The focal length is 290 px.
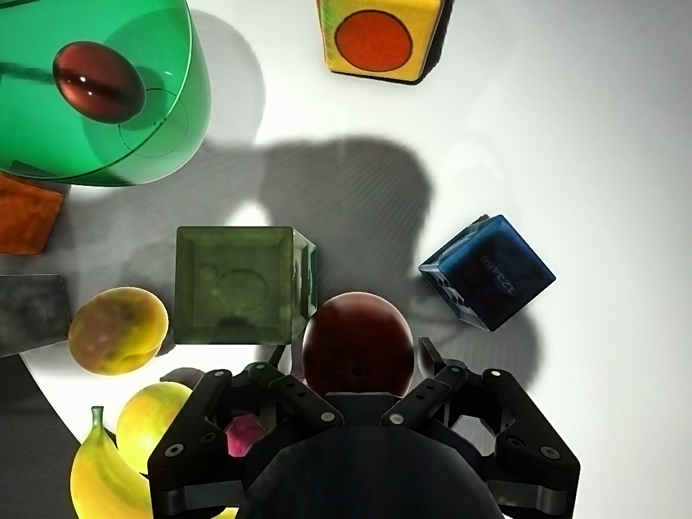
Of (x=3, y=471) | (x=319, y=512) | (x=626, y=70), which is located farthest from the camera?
(x=3, y=471)

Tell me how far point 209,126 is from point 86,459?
0.272m

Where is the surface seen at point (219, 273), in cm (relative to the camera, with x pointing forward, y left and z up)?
(13.4, 5.8, -0.6)

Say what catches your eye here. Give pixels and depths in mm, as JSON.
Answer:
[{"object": "toy plum", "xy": [107, 73], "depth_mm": 201}, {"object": "blue cube", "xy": [509, 271], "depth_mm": 185}, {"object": "yellow fruit", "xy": [129, 319], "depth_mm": 191}]

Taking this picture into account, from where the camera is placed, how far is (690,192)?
0.238m

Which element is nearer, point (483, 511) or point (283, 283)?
point (483, 511)

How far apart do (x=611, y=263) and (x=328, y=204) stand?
23.5cm

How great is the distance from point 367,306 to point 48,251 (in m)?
0.271

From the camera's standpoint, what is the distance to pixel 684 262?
23.5 centimetres

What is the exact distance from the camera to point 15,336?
0.202 m

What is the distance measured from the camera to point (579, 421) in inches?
9.06

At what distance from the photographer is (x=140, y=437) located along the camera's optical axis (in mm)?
182

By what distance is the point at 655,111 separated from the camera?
241 millimetres

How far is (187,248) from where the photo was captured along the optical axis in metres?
0.133

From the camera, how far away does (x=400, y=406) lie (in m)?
0.114

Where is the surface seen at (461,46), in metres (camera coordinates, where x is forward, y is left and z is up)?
(0.246, -0.098, 0.180)

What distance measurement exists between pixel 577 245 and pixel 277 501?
275 millimetres

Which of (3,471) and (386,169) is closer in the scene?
(386,169)
